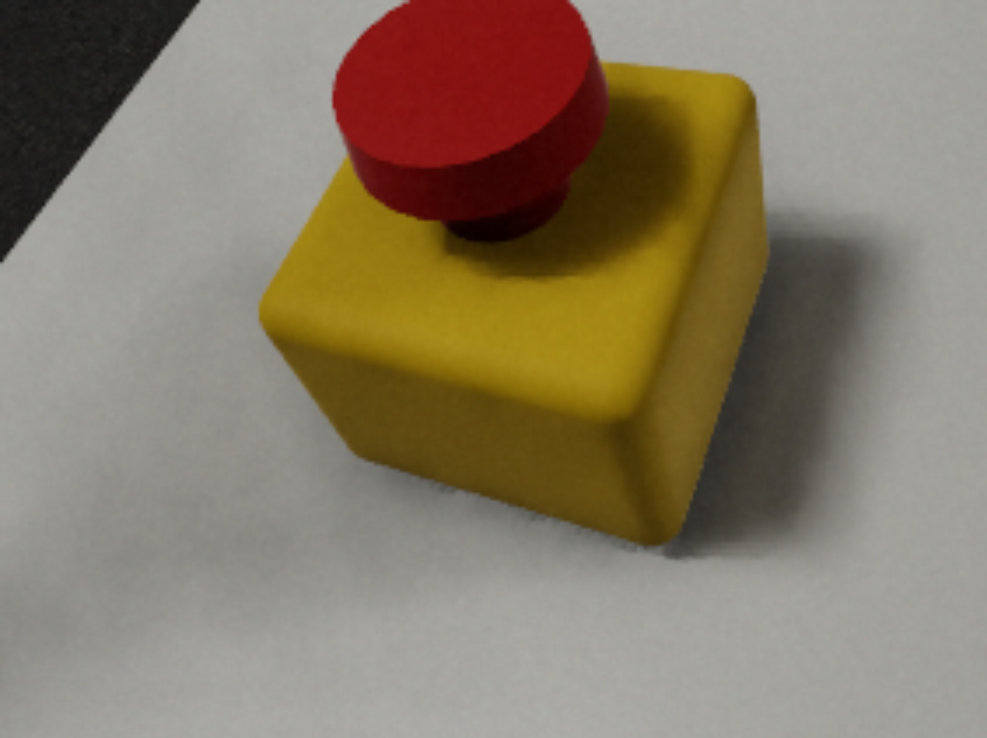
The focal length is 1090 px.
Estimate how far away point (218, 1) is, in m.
0.339
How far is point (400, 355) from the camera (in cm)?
17.1
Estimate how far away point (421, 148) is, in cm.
15.4
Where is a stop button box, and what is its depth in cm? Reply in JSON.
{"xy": [460, 243], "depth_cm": 17.9}
